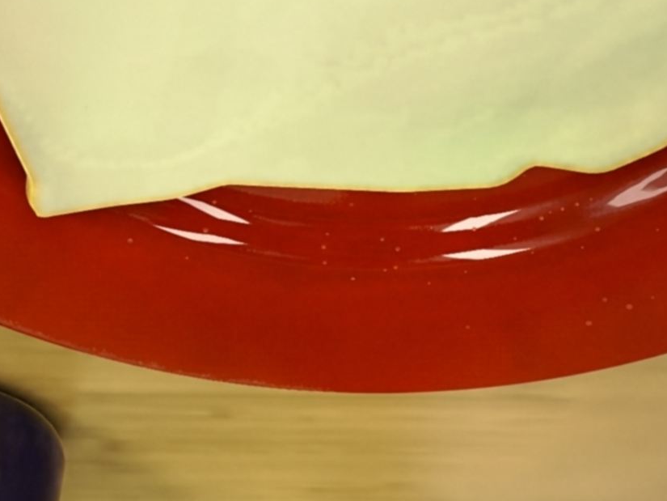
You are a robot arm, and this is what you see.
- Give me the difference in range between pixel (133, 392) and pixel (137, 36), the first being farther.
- The depth of pixel (133, 392) exceeds that of pixel (137, 36) by 6.0 inches.
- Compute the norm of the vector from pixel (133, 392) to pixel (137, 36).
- A string stretched from pixel (133, 392) to pixel (137, 36) would measure 6.8 inches.
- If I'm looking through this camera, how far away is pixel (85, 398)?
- Pixel (85, 398) appears at a camera distance of 13.4 inches.
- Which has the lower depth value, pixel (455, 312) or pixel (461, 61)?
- Looking at pixel (455, 312) and pixel (461, 61), the camera sits closer to pixel (461, 61).
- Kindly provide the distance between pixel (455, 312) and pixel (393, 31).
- The estimated distance from pixel (393, 31) to pixel (455, 312) is 3.8 inches.
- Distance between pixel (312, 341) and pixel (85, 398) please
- Taking depth into account, pixel (312, 341) and pixel (85, 398) are 3.9 inches apart.
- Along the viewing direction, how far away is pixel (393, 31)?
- From the look of it, pixel (393, 31) is 7.2 inches from the camera.
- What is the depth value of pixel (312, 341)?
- The image puts pixel (312, 341) at a depth of 10.6 inches.
